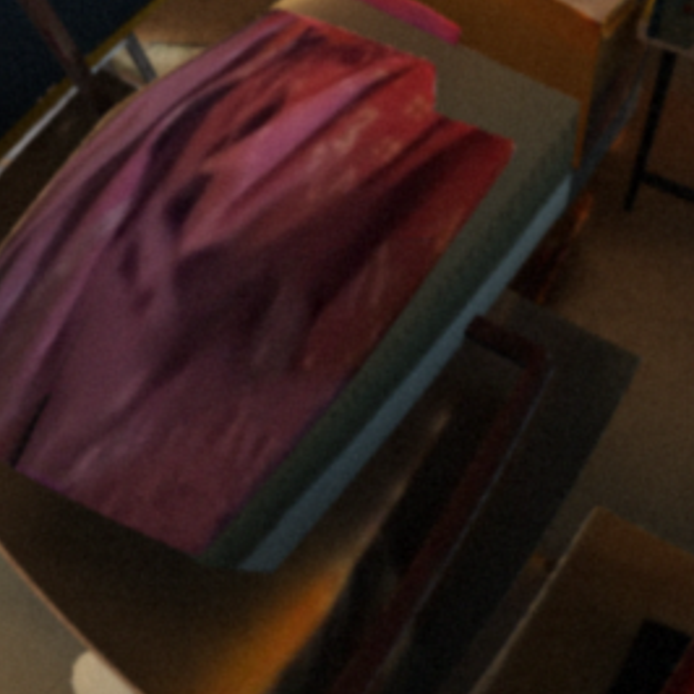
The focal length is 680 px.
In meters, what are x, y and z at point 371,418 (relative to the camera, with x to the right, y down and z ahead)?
(0.022, 0.065, 0.618)

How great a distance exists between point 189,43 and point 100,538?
6.099ft

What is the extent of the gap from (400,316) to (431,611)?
0.979 ft

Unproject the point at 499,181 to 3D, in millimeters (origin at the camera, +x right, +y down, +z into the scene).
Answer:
(132, -141, 564)

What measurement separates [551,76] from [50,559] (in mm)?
1155

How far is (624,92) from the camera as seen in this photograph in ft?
4.408

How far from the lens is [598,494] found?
4.463 ft

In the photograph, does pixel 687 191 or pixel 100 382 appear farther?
pixel 687 191

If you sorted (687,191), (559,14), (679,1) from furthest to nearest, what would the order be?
(687,191)
(559,14)
(679,1)

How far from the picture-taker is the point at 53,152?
3.063 feet

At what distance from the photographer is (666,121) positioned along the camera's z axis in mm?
1662

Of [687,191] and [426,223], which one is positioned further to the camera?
[687,191]

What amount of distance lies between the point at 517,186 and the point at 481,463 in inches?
10.38

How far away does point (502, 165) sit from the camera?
0.565 metres

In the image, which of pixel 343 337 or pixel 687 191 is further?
pixel 687 191

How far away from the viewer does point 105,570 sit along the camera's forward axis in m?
0.703

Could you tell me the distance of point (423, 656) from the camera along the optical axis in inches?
24.25

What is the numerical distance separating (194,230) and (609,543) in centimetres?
50.7

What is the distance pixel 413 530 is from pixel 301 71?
0.461 meters

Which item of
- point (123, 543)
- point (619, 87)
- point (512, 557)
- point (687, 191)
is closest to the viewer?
point (512, 557)

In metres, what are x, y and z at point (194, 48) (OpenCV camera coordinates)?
(-0.530, -0.967, 2.078)

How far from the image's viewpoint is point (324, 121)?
0.587m

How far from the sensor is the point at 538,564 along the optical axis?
52.47 inches
